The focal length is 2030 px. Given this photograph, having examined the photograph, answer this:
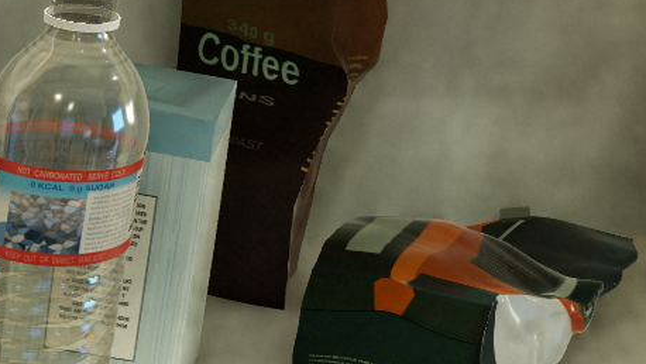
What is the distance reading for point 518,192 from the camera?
1137 mm

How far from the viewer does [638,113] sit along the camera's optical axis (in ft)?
3.759

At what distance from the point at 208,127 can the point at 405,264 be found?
0.418 feet

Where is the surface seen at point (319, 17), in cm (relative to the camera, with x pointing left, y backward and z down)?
(0.2, -95.8, -7.7)

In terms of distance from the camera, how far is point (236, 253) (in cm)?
99.7

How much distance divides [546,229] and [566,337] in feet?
0.523

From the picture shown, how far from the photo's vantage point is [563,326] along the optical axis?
3.029 ft

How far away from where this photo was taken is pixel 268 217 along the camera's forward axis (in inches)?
38.86

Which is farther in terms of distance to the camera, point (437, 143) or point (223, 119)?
point (437, 143)

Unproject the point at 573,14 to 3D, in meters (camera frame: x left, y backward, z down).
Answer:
(-0.137, -1.109, -0.091)

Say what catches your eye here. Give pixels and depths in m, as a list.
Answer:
- green coffee packet (461, 313): 0.896 m
- plastic water bottle (59, 260): 0.760 m

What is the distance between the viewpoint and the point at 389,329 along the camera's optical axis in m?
0.905

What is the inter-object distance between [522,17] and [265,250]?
0.695ft

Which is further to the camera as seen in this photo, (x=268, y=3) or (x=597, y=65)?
(x=597, y=65)

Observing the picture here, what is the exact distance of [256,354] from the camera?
3.102 feet

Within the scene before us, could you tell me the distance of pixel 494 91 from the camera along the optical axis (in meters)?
1.109

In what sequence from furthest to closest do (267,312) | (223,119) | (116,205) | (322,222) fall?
(322,222)
(267,312)
(223,119)
(116,205)

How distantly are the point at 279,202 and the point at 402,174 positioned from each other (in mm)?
142
